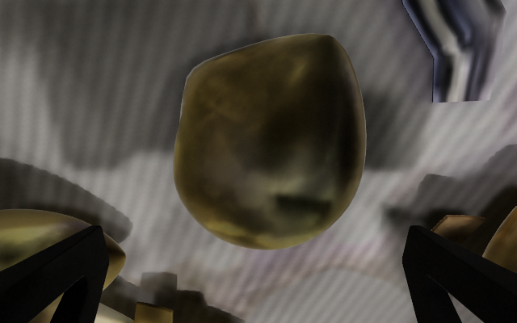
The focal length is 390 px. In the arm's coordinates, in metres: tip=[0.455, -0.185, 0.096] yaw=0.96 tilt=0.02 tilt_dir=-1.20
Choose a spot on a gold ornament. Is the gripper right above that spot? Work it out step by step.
Gold ornament: at (292, 106)
Spot straight below the gripper: (256, 206)
Offset right in the image ≈ 0.011 m
Offset up in the image ≈ 0.032 m
Image right, in the arm's axes = (cos(yaw), sin(yaw)) = (cos(0.96), sin(0.96)) = (0.574, 0.819)
Image up, in the arm's axes = (-sin(yaw), cos(yaw)) = (-0.819, 0.574)
Move = offset right × image right + offset up × image up = 0.011 × (0.574, 0.819) + 0.032 × (-0.819, 0.574) = (-0.020, 0.027) m
Target = tip + move = (0.455, -0.185) + (-0.020, 0.027) = (0.435, -0.158) m
Length of the move = √((-0.020)² + 0.027²) = 0.034 m
Lined up (within 0.02 m)? 0.034 ≥ 0.02, so no
